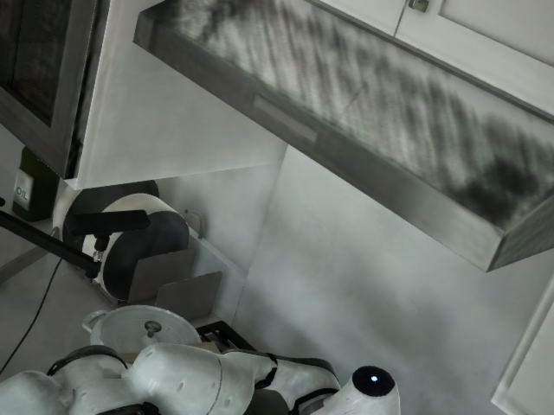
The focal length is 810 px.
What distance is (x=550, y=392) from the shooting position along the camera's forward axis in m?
1.17

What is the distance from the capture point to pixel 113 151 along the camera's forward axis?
1514 millimetres

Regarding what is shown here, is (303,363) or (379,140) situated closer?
(379,140)

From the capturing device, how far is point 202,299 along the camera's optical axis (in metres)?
2.07

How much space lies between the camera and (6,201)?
234.6cm

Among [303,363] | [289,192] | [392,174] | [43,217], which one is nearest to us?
[392,174]

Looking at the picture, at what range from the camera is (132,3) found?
1.37m

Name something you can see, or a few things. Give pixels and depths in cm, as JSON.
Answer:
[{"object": "pot", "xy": [90, 319], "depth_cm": 172.3}, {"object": "hob grate", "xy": [230, 333], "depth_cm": 199.9}]

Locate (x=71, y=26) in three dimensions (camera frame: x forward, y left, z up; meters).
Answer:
(1.381, 0.351, 0.310)

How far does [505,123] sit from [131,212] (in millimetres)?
778

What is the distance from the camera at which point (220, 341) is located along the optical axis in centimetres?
202.8

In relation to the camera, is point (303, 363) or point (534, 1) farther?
point (303, 363)

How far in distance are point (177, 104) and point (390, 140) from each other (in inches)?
23.47

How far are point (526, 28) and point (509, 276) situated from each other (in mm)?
555

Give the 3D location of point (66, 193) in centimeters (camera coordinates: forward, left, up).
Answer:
(200.9, 52.3, 3.5)

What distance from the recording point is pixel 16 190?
2265 millimetres

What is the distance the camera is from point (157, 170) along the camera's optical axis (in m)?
1.62

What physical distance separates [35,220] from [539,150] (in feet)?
5.22
